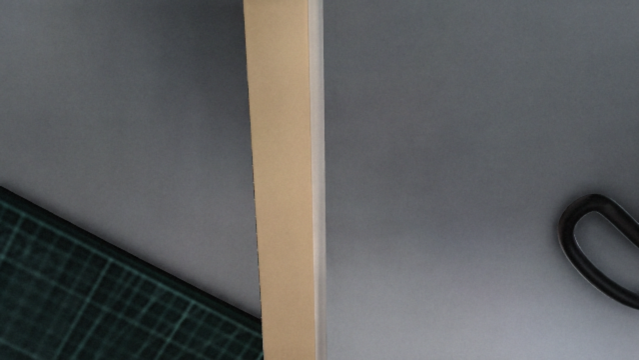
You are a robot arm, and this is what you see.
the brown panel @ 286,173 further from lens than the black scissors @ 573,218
no
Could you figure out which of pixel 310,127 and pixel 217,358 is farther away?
pixel 217,358
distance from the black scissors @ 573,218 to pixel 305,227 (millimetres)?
305
